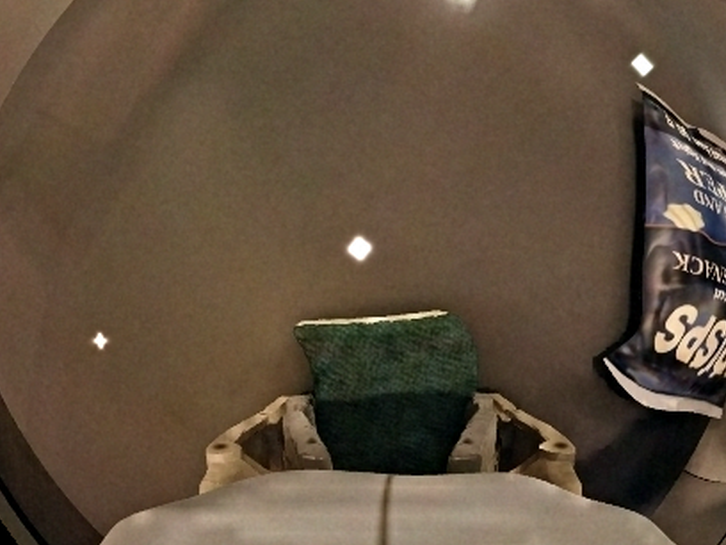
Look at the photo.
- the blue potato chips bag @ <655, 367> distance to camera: 125 mm
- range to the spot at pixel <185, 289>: 173 mm
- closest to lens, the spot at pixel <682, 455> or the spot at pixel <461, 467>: the spot at pixel <461, 467>
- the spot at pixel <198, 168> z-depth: 177 mm
